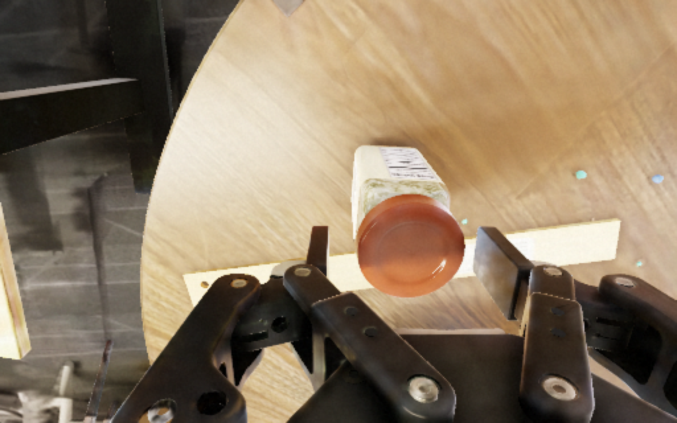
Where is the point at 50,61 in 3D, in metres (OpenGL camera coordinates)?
(-0.893, 0.466, -1.217)

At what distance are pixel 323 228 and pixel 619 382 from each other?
32.6 centimetres

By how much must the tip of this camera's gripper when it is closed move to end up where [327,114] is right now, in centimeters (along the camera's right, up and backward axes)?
(-3.4, 7.3, -6.9)

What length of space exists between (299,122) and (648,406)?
0.689 ft

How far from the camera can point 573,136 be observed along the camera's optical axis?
0.249 metres

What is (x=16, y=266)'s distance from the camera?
59.52 inches

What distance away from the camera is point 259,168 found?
0.256 m

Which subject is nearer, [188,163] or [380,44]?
[380,44]

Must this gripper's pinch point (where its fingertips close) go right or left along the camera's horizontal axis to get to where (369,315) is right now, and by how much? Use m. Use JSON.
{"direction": "left", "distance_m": 0.020}

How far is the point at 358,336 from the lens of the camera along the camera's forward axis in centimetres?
8.7

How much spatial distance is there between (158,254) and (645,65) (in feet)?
1.104

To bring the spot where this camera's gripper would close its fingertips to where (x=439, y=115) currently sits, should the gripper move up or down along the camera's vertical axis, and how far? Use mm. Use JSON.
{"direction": "up", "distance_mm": 72}

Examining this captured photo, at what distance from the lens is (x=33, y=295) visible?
61.55 inches

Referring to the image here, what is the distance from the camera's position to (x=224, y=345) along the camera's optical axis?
9.6 cm

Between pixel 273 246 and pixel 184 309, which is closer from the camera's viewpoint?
pixel 273 246

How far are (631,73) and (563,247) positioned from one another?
11.7 cm

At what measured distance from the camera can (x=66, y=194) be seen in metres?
1.391

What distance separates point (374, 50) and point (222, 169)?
0.396 feet

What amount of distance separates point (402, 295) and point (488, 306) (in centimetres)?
16.1

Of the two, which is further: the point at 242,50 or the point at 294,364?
the point at 294,364

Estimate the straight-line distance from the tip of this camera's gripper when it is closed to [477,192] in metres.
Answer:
0.115

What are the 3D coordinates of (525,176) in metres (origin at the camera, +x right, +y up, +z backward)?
(0.124, 0.023, -0.259)

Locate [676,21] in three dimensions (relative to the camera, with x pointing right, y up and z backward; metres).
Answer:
(0.193, 0.108, -0.223)

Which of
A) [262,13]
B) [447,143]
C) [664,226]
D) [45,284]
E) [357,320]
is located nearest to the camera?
[357,320]

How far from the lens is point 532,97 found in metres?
0.239

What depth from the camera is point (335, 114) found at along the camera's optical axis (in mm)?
243

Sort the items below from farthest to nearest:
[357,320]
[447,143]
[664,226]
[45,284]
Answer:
1. [45,284]
2. [664,226]
3. [447,143]
4. [357,320]
